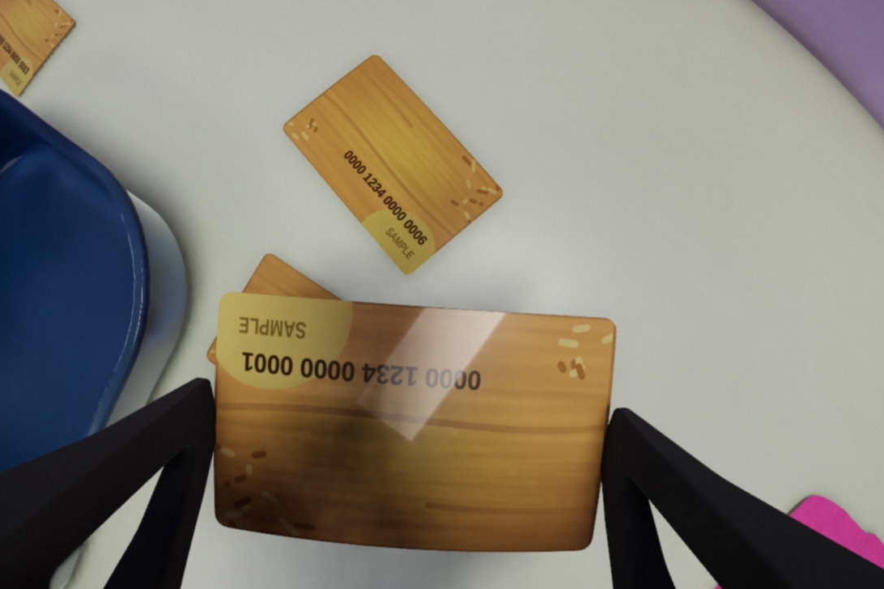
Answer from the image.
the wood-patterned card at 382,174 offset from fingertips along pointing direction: 13.3 centimetres.
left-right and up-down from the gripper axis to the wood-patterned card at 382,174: 1.8 centimetres to the left; 0.9 centimetres up.
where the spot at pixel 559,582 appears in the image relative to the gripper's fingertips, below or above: Below.
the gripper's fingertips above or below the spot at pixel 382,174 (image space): Below.
